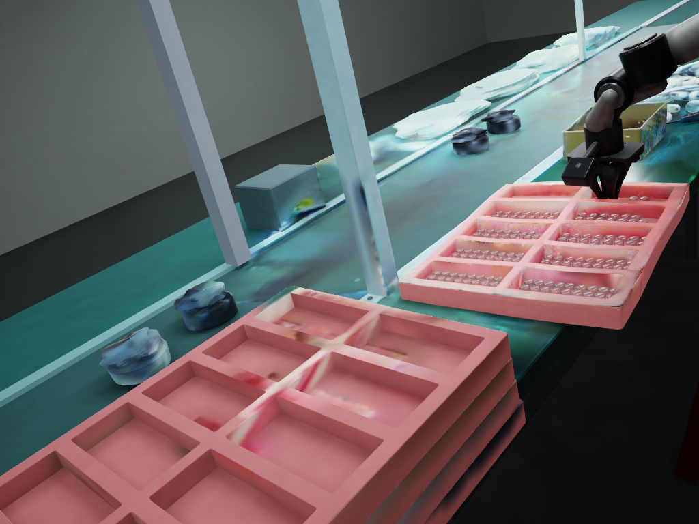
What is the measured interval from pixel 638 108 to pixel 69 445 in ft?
4.180

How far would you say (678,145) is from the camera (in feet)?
4.084

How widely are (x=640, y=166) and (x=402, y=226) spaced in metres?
0.473

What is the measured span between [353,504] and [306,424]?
130 millimetres

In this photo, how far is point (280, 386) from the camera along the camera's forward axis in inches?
23.27

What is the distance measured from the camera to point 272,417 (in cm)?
57.9

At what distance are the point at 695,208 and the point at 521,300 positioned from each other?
1.750 meters

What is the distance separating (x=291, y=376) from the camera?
0.603 meters

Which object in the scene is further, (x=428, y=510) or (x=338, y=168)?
(x=338, y=168)

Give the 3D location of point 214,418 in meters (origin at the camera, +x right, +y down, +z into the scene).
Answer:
(-0.133, 0.154, 0.605)

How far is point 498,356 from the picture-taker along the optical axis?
0.576m

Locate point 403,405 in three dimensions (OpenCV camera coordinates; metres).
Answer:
(0.049, 0.130, 0.557)

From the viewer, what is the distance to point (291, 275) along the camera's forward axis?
1118 millimetres

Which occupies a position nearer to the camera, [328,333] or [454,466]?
[454,466]

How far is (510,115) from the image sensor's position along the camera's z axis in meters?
1.630

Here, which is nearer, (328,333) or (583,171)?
(328,333)

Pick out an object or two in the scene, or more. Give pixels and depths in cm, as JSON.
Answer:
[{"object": "pale upright post", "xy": [352, 160], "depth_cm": 85.6}, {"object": "grey box", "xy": [278, 211], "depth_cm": 129.7}, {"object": "pink plastic tray", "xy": [516, 271], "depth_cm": 85.8}]

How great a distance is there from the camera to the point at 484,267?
0.905 metres
